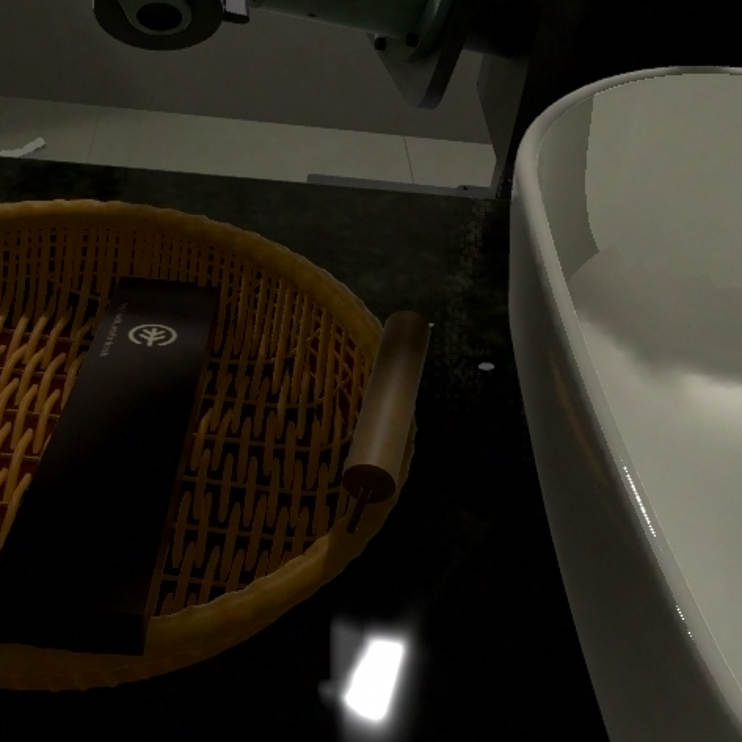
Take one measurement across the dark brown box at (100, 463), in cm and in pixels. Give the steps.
Physical size ≈ 4.0 cm
Edge pixels: (44, 451), (181, 482)
Apparent size = √((181 − 44)² + (482 − 451)²) = 140 px
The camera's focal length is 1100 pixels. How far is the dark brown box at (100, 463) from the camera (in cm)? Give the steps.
Depth = focal length × physical size ÷ apparent size = 1100 × 4.0 ÷ 140 = 31.4 cm
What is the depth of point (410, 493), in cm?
38.4
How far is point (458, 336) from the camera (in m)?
0.460
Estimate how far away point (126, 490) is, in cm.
30.1
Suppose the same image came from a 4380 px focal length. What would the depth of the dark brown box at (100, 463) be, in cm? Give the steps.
Depth = focal length × physical size ÷ apparent size = 4380 × 4.0 ÷ 140 = 125.1 cm
